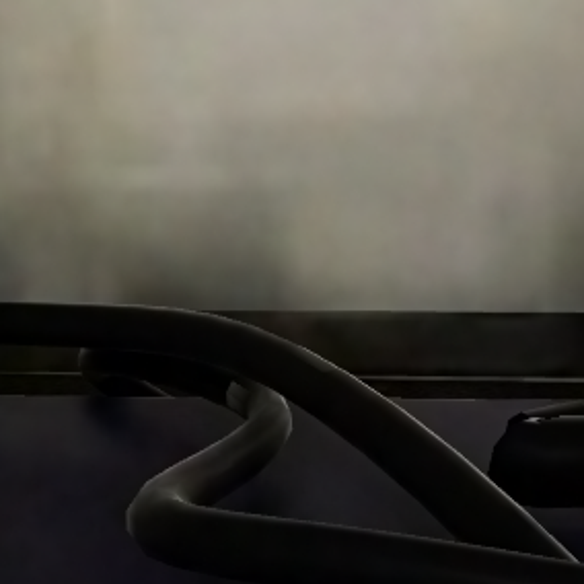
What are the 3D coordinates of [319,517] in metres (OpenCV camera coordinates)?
(0.003, 0.026, 0.161)

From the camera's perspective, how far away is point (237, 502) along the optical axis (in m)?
0.166

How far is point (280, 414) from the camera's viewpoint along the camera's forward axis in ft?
0.530

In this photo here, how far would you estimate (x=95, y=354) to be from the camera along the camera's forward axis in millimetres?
199

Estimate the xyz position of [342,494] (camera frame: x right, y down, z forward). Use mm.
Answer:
(6, 24, 166)

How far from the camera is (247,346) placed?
0.161 metres

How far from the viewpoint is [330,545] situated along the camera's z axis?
0.337ft

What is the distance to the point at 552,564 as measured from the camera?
9.9 cm

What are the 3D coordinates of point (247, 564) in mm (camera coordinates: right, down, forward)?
(-3, 20, 106)

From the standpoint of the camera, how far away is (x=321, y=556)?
0.337 ft

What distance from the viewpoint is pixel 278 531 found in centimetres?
10.5

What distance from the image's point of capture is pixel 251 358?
6.30 inches
